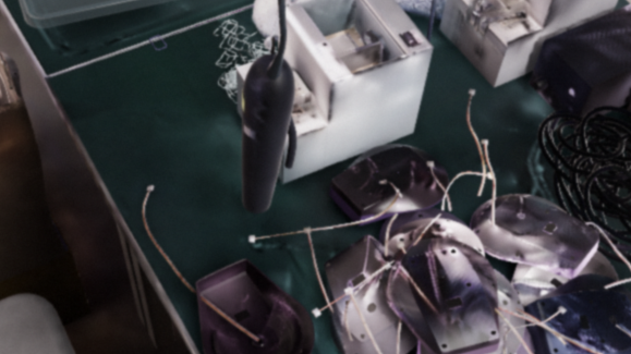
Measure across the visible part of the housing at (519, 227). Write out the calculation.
Real size ≈ 14.1 cm
Opposite edges: (473, 214), (597, 250)
Size in pixels = sqrt((597 - 473)^2 + (250 - 214)^2) = 129 px
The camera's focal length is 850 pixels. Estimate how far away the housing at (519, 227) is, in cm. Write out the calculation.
Depth = focal length * real size / size in pixels = 850 * 14.1 / 129 = 92.9 cm
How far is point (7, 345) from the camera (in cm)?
139.4
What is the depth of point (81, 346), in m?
1.674
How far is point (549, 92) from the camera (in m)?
1.084
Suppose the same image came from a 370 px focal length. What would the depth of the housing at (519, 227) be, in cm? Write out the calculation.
Depth = focal length * real size / size in pixels = 370 * 14.1 / 129 = 40.4 cm
